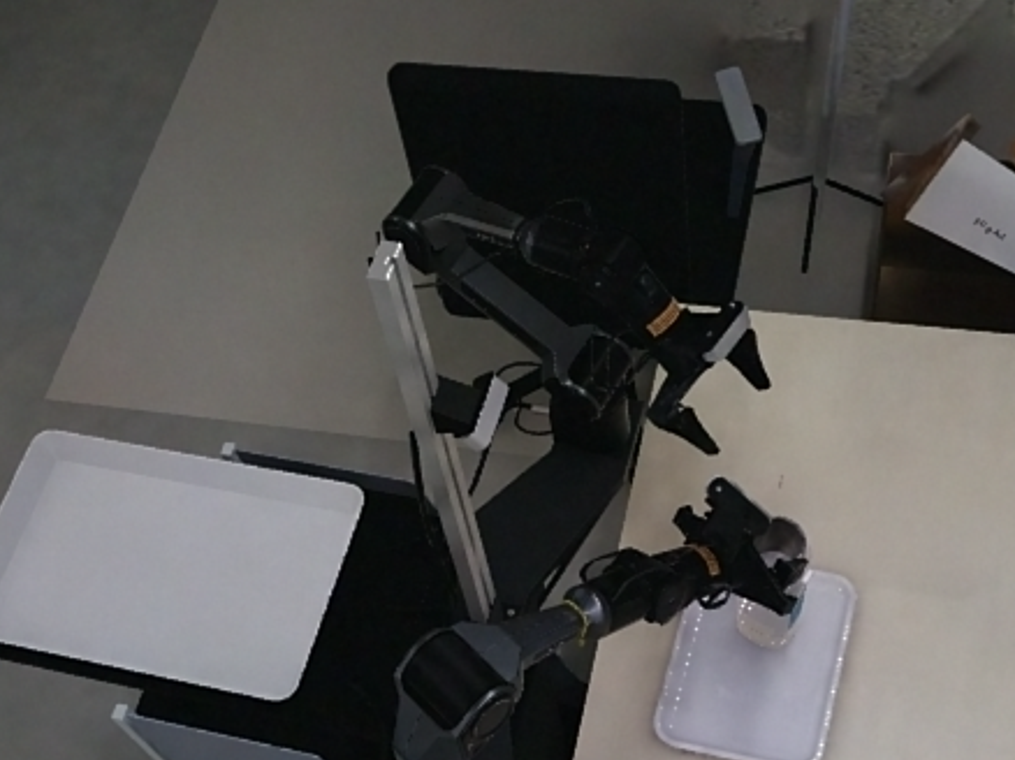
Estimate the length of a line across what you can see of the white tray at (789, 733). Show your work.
Actual span ≈ 19.4 cm
Edges: (674, 643), (838, 678)
Apparent span = √((838 − 674)² + (678 − 643)²) = 168 px
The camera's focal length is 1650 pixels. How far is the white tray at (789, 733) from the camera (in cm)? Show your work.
Depth = focal length × actual span ÷ apparent span = 1650 × 19.4 ÷ 168 = 190.5 cm
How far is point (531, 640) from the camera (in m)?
1.501
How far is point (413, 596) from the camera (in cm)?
202.4
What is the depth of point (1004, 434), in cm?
206.8
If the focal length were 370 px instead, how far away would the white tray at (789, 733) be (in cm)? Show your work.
Depth = focal length × actual span ÷ apparent span = 370 × 19.4 ÷ 168 = 42.7 cm
